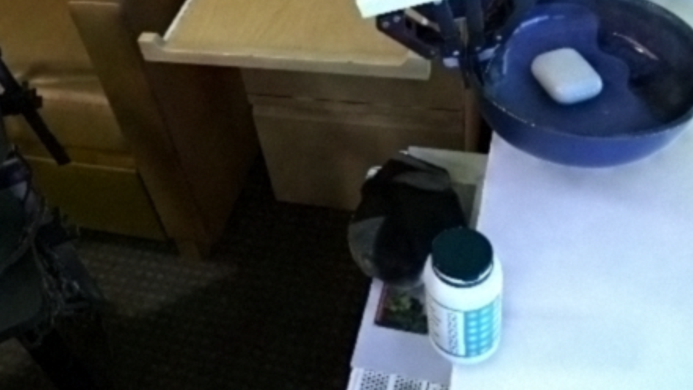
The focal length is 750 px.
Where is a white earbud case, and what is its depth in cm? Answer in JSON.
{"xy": [563, 85], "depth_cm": 63.6}
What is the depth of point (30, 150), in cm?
151.7
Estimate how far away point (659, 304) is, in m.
0.551
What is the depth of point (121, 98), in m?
1.273
